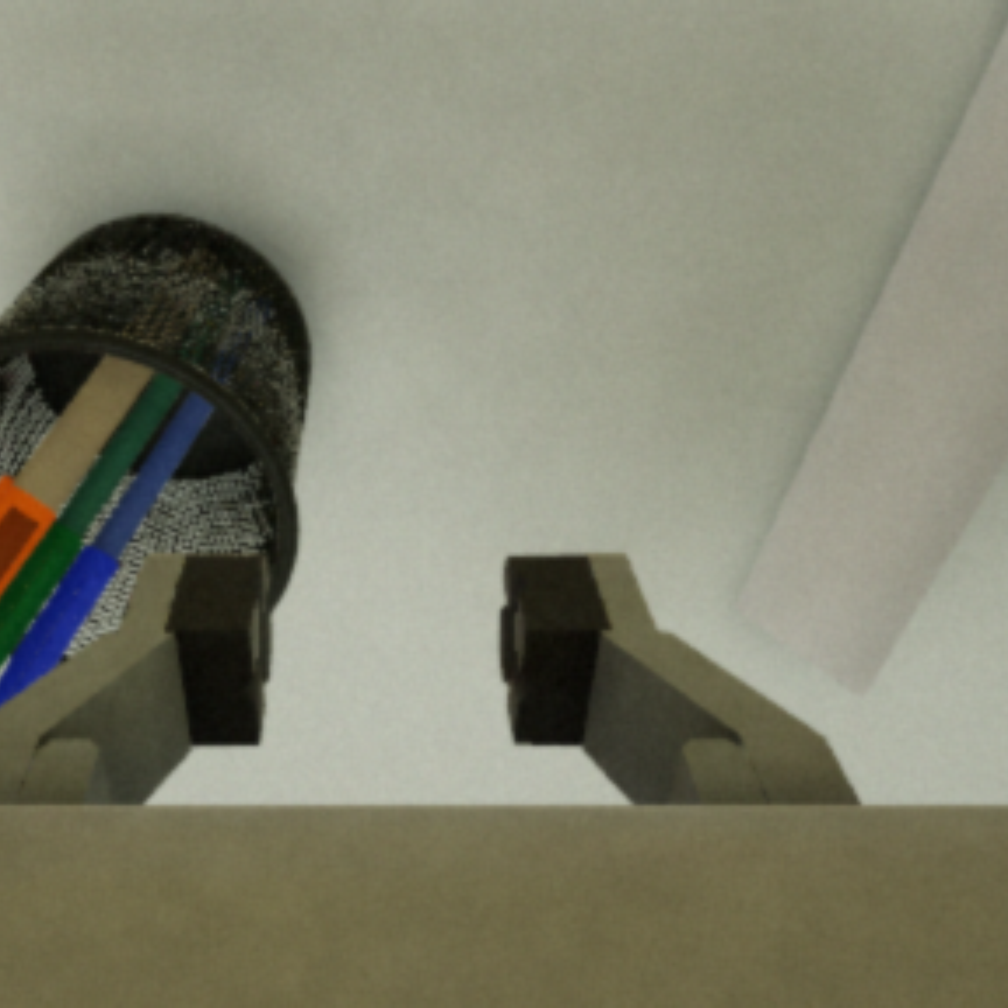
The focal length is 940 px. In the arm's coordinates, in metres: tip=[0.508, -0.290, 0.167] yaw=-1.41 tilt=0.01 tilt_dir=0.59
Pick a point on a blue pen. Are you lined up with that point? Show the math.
Blue pen: at (64, 603)
Spot straight below the gripper: (381, 227)
Error right in the picture ≈ -0.075 m
Error up in the picture ≈ -0.063 m
Picture right, in the arm's axes = (cos(yaw), sin(yaw)) = (cos(-1.41), sin(-1.41)) = (0.160, -0.987)
Picture up, in the arm's axes = (-sin(yaw), cos(yaw)) = (0.987, 0.160)
Move = error right × picture right + error up × picture up = -0.075 × (0.160, -0.987) + (-0.063) × (0.987, 0.160) = (-0.074, 0.064) m
New position = tip + move = (0.508, -0.290) + (-0.074, 0.064) = (0.434, -0.226) m
Length of the move = √((-0.074)² + 0.064²) = 0.098 m
Lined up (within 0.02 m)? 0.098 ≥ 0.02, so no
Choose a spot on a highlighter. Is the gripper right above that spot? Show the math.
Highlighter: at (36, 484)
Spot straight below the gripper: (381, 227)
Error right in the picture ≈ -0.081 m
Error up in the picture ≈ -0.038 m
Picture right, in the arm's axes = (cos(yaw), sin(yaw)) = (cos(-1.41), sin(-1.41)) = (0.160, -0.987)
Picture up, in the arm's axes = (-sin(yaw), cos(yaw)) = (0.987, 0.160)
Move = error right × picture right + error up × picture up = -0.081 × (0.160, -0.987) + (-0.038) × (0.987, 0.160) = (-0.050, 0.074) m
New position = tip + move = (0.508, -0.290) + (-0.050, 0.074) = (0.458, -0.216) m
Length of the move = √((-0.050)² + 0.074²) = 0.089 m
Lined up (within 0.02 m)? 0.089 ≥ 0.02, so no
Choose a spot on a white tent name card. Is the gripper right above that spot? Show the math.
White tent name card: at (880, 491)
Spot straight below the gripper: (381, 227)
Error right in the picture ≈ 0.151 m
Error up in the picture ≈ -0.074 m
Picture right, in the arm's axes = (cos(yaw), sin(yaw)) = (cos(-1.41), sin(-1.41)) = (0.160, -0.987)
Picture up, in the arm's axes = (-sin(yaw), cos(yaw)) = (0.987, 0.160)
Move = error right × picture right + error up × picture up = 0.151 × (0.160, -0.987) + (-0.074) × (0.987, 0.160) = (-0.049, -0.161) m
New position = tip + move = (0.508, -0.290) + (-0.049, -0.161) = (0.459, -0.451) m
Length of the move = √((-0.049)² + (-0.161)²) = 0.168 m
Lined up (within 0.02 m)? 0.168 ≥ 0.02, so no
